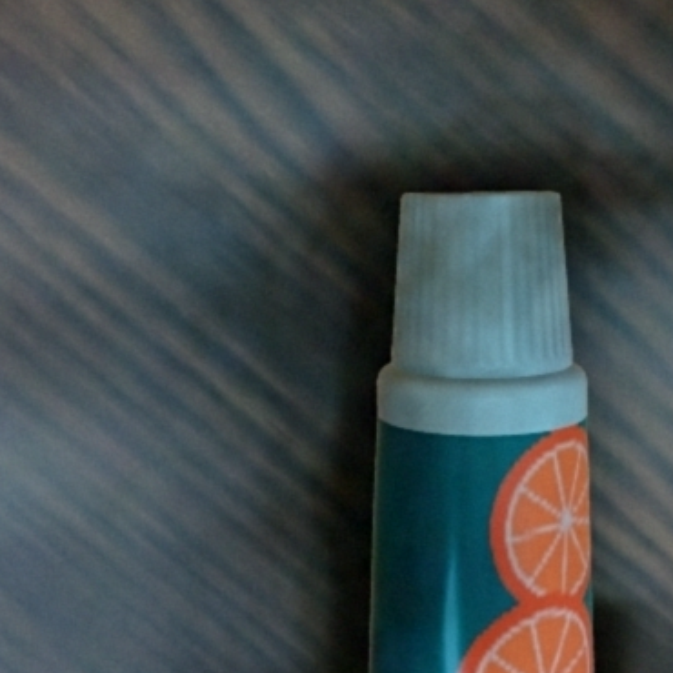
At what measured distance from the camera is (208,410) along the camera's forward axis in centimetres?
12.7

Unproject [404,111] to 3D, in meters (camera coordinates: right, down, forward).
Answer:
(0.007, -0.025, 0.120)

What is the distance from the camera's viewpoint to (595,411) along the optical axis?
0.123 metres

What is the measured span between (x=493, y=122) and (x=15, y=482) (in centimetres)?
6.7

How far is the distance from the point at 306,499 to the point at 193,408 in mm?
16

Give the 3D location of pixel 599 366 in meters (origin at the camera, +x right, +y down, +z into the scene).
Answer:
(0.029, 0.003, 0.123)

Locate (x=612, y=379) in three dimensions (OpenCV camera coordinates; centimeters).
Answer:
(3.1, 0.5, 12.3)

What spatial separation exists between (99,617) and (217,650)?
0.045ft

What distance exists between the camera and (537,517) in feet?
0.343

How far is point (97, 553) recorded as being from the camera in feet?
0.429

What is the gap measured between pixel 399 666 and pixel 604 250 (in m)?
0.048

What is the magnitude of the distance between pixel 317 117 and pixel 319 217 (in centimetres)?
1.1

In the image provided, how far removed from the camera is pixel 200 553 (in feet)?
0.426

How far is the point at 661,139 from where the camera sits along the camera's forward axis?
11.8 centimetres

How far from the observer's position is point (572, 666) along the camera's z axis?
10.9cm

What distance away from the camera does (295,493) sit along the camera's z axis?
0.128 meters

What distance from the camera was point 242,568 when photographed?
130 mm
